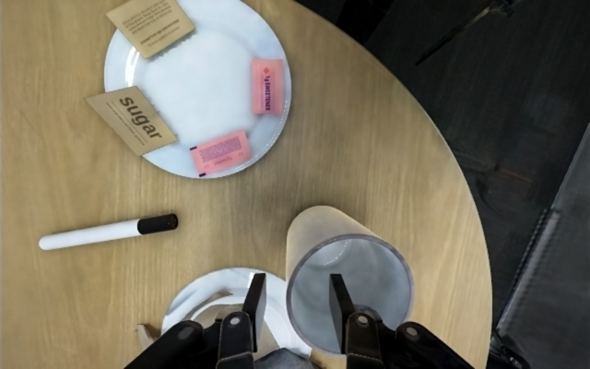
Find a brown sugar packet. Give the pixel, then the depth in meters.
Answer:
[135, 116], 0.229 meters

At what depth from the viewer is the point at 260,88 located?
235 mm

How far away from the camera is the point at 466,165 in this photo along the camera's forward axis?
103.4 cm

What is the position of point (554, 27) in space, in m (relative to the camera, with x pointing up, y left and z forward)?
(0.695, -1.148, 0.980)

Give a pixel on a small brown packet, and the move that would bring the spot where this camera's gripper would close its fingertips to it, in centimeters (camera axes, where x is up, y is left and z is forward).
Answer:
(145, 35), offset (21.3, 15.1, 7.8)

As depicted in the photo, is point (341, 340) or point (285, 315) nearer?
point (341, 340)

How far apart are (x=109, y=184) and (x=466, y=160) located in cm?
127.8

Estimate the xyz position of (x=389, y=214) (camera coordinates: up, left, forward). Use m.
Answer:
(-0.037, -0.117, 0.273)

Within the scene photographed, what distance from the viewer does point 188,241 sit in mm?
261

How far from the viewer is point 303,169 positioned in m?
0.260

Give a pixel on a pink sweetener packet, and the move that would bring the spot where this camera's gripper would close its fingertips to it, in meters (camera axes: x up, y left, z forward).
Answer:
(267,97), offset (0.157, 0.030, 0.092)

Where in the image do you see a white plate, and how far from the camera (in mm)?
[226, 42], 237 mm

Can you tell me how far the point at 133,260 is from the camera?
260mm

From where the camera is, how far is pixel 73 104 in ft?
0.773

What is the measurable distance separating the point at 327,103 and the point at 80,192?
0.294 meters

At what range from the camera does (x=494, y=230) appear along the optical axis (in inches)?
42.74

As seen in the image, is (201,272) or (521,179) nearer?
(201,272)

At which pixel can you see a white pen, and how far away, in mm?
(73,235), 236 mm

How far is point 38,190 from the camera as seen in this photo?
0.799 feet

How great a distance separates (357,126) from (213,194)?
184 mm

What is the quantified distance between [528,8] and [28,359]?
1.793m

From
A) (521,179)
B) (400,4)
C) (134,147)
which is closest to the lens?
(134,147)
